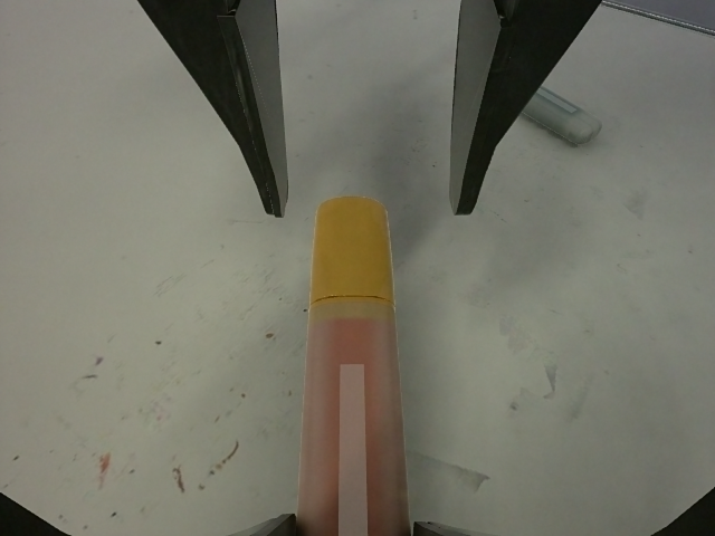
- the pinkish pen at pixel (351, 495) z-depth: 9.9 centimeters
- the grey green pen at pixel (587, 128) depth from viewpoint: 29.4 centimeters
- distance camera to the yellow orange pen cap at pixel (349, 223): 14.7 centimeters
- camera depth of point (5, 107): 30.3 centimeters
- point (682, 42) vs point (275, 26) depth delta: 25.3 centimeters
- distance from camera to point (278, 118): 14.7 centimeters
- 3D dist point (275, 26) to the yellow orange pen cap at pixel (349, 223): 6.4 centimeters
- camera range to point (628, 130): 31.9 centimeters
